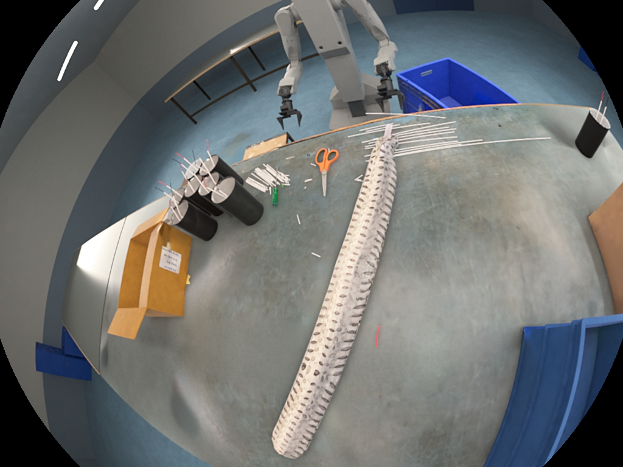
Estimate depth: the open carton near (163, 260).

0.696 m.

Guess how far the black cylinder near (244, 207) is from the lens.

0.667 m.

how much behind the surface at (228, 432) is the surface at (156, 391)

0.156 m.

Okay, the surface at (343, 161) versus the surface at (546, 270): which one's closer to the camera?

The surface at (546, 270).

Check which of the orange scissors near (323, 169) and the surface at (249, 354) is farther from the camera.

The orange scissors near (323, 169).

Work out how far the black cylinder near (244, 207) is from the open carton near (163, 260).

0.375 m.

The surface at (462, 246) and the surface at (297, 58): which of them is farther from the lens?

The surface at (297, 58).

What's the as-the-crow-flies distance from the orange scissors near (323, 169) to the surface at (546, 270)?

0.718 m.

